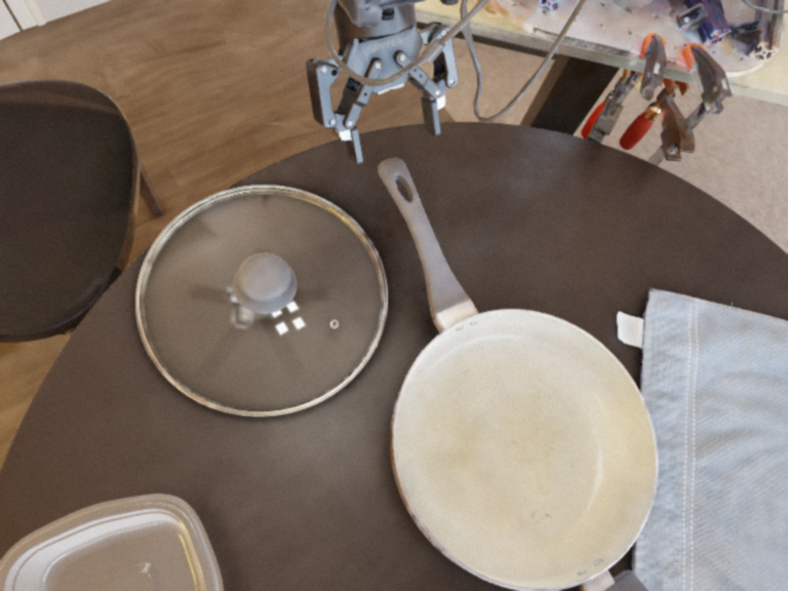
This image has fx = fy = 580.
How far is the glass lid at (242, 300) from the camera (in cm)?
61.7
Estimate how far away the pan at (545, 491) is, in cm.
60.9
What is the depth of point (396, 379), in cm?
63.9
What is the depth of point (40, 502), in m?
0.547
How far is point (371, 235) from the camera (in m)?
0.696
